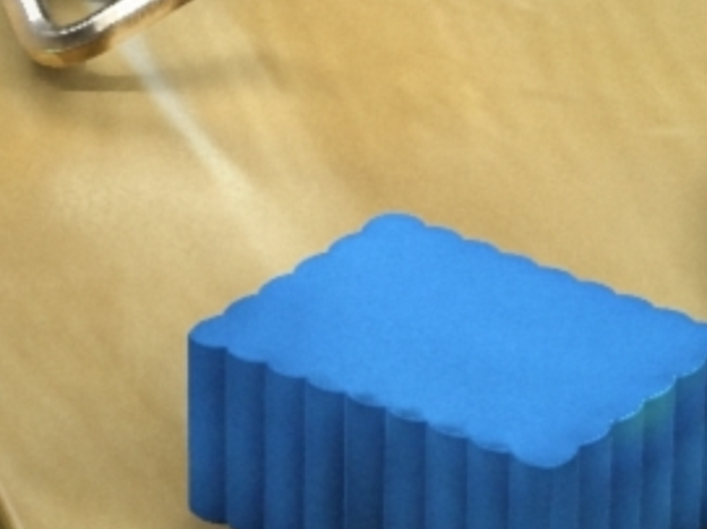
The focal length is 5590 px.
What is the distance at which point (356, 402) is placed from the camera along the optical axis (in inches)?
29.74

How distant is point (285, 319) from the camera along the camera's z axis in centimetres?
77.4

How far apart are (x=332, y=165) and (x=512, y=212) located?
0.105ft

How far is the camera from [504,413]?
2.465 feet

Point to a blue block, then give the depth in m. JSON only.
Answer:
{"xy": [455, 386], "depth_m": 0.757}

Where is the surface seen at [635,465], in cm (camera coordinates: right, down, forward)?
(3.8, 2.7, 75.6)

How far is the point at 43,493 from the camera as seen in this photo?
2.593 feet

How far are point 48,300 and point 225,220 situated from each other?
0.036 meters

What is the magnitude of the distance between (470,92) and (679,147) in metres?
0.038

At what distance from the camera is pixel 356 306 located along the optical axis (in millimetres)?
777

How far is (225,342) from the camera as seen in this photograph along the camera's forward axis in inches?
30.28

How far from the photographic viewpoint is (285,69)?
2.964ft

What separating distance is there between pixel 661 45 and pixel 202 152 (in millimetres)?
82

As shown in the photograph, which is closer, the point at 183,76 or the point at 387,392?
the point at 387,392

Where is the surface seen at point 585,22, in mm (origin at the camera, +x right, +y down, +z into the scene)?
(38, -40, 917)

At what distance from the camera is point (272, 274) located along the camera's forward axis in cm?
84.4
